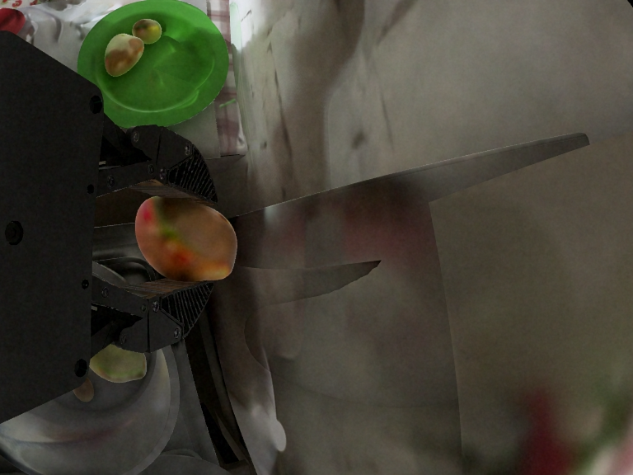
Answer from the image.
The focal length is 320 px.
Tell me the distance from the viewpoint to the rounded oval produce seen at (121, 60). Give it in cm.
30.4 cm, roughly.

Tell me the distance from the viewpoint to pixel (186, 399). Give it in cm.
33.5 cm, roughly.

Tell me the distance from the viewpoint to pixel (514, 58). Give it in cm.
11.1 cm, roughly.

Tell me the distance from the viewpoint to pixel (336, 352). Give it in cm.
21.3 cm, roughly.

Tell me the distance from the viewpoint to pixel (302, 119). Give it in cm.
34.0 cm, roughly.

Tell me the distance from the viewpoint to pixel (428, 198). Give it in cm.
15.1 cm, roughly.

